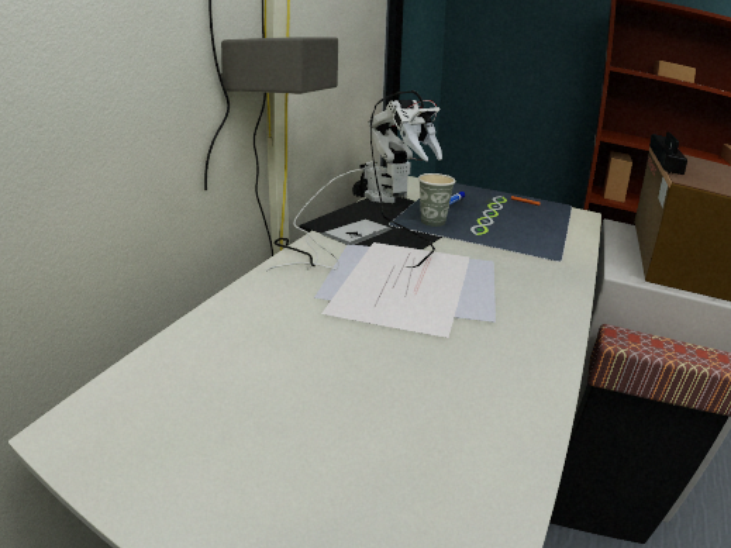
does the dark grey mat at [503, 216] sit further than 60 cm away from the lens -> yes
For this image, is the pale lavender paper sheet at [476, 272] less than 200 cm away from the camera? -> yes
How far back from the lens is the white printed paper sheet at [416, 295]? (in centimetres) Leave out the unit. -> 78.7
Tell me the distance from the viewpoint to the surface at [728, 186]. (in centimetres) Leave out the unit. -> 80.5
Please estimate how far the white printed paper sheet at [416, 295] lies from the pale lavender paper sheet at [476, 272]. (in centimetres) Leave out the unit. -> 14.7
